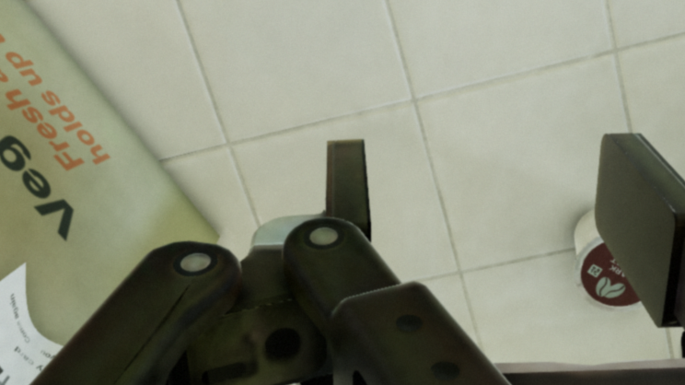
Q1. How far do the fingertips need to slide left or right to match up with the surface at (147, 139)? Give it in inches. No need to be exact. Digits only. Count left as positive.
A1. +5

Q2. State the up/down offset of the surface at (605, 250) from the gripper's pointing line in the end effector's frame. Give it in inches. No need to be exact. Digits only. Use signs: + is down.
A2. +6

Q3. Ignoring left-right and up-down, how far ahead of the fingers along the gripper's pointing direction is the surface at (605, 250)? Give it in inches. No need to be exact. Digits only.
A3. 9

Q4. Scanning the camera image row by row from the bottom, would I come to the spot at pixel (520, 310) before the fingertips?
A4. yes

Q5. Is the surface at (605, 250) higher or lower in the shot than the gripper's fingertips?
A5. lower

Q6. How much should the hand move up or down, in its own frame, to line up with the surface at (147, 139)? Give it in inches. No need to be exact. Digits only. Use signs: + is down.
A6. +4

